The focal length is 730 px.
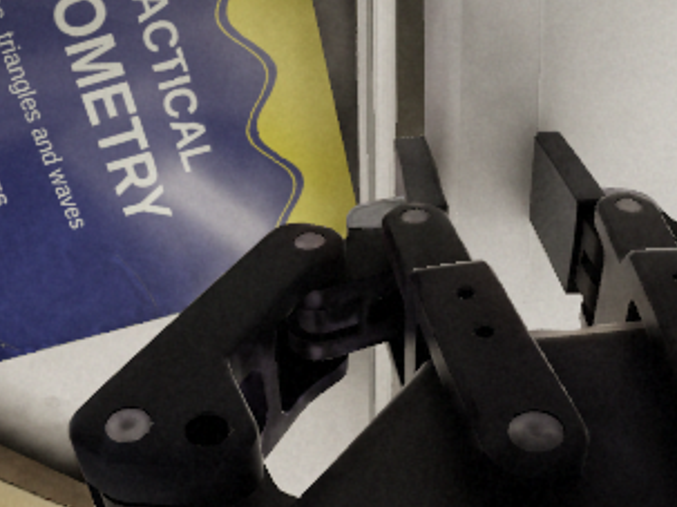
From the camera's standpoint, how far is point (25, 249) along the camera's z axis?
10.36 inches

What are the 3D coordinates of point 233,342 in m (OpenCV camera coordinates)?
(-0.014, 0.012, 0.097)

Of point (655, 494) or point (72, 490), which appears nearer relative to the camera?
point (655, 494)

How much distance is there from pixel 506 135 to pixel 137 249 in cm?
16.5

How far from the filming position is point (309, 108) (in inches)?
10.17

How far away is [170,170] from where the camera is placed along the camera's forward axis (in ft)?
0.853

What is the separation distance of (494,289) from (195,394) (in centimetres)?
4.1

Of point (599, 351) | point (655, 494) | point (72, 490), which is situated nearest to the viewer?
point (655, 494)

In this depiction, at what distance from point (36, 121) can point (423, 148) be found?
151mm

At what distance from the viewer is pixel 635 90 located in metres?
0.170

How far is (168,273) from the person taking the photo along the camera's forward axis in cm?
28.2

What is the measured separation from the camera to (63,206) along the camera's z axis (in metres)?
0.258

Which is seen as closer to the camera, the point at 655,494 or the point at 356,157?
the point at 655,494

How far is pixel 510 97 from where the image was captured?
6.02 inches

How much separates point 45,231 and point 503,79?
186 millimetres

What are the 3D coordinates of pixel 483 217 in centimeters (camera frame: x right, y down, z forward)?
(3.3, -0.8, 16.6)

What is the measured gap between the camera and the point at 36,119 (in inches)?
9.39
